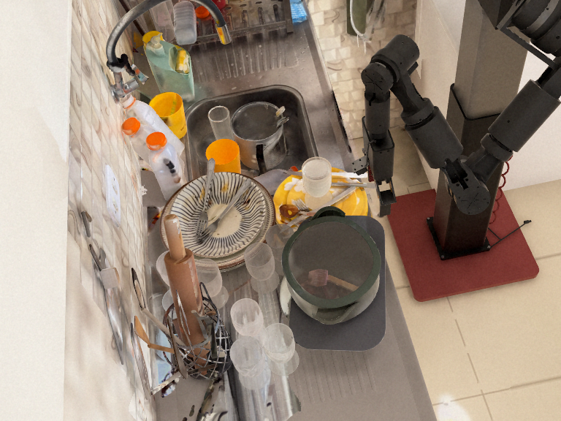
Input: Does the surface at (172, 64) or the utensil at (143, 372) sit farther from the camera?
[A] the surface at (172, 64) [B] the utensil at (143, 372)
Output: A
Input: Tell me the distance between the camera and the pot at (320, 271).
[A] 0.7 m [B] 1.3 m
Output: B
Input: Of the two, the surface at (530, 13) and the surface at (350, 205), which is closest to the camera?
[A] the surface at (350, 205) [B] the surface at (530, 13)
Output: B
